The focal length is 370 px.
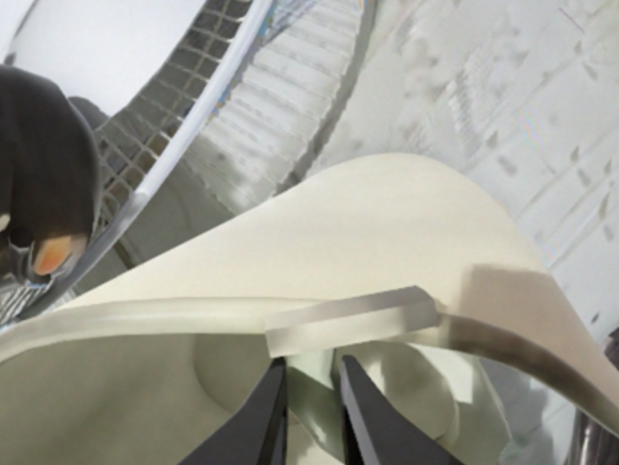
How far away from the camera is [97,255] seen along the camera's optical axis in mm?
136

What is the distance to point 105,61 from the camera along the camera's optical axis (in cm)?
14.9

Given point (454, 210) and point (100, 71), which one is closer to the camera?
point (454, 210)

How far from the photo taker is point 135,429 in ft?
0.406

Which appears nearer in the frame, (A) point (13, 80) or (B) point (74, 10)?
(A) point (13, 80)

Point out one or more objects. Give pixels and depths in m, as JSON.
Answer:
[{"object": "white wire fan guard", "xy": [242, 42], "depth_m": 0.123}]

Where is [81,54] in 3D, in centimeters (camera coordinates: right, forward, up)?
(-11.4, 14.8, 8.9)

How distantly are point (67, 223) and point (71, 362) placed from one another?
0.065 metres

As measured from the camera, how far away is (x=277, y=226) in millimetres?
74

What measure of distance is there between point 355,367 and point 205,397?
0.140 m

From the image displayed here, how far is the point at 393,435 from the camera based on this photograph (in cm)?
6.0

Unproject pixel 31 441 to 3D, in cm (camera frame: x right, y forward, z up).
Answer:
(-7.5, 6.9, -5.4)

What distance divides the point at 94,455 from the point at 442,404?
16.6 centimetres

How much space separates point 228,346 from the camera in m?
0.204

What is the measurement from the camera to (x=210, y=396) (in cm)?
20.0

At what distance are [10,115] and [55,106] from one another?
32 mm

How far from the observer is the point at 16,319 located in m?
0.138

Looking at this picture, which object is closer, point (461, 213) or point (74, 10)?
point (461, 213)
